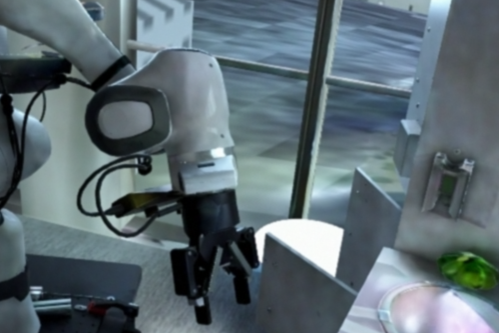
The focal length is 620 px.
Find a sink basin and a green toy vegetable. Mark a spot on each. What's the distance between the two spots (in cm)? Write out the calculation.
Sink basin: at (474, 322), depth ≈ 74.1 cm
Green toy vegetable: at (463, 262), depth ≈ 74.5 cm
Gap across the image ≈ 7.2 cm
Depth gap = 74.5 - 74.1 = 0.4 cm
Straight-line distance = √(gap across the image² + depth gap²) = √(7.2² + 0.4²) = 7.2 cm
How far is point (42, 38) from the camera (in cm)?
83.3
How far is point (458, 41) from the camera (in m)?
0.690
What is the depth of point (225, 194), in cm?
78.2
